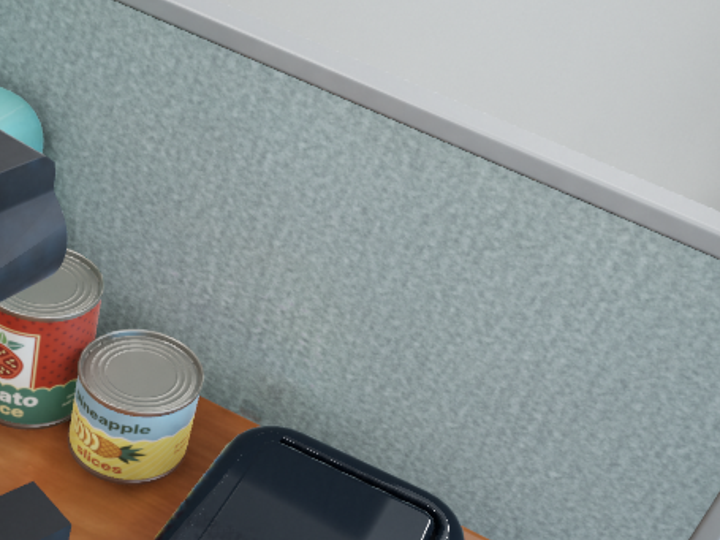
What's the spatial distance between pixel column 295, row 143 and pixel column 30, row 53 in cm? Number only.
16.5
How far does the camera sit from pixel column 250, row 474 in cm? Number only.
53.4
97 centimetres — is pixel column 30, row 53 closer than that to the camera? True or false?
True
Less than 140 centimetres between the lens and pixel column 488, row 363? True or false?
True
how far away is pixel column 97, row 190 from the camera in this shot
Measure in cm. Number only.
61.9
